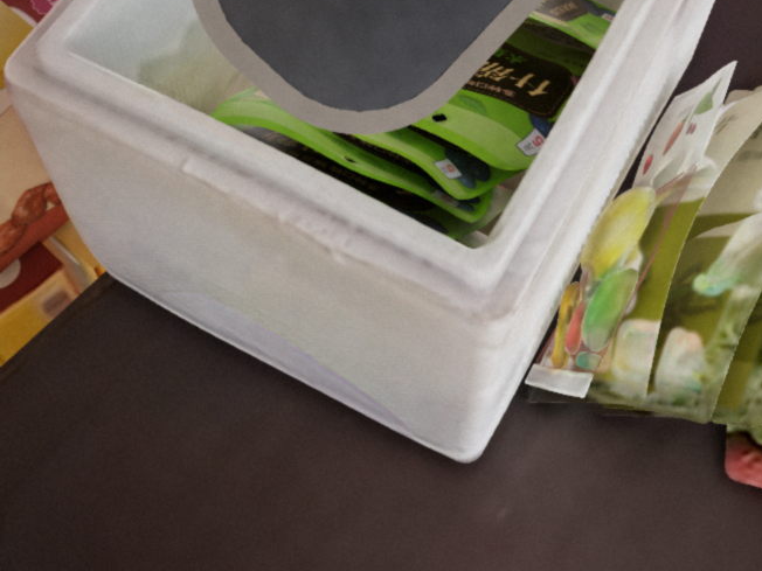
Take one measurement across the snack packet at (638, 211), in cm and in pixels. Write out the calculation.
Physical size ≈ 16.7 cm
Edges: (551, 391), (701, 84)
Apparent size = sqrt((701 - 551)^2 + (391 - 84)^2) = 342 px
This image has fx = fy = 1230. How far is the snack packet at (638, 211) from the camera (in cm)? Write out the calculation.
Distance from the camera = focal length * physical size / apparent size = 1230 * 16.7 / 342 = 60.1 cm
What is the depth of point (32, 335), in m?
1.02
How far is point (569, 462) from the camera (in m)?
0.57
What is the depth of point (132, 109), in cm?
44.5
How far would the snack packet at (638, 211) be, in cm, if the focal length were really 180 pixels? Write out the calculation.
Distance from the camera = focal length * physical size / apparent size = 180 * 16.7 / 342 = 8.8 cm
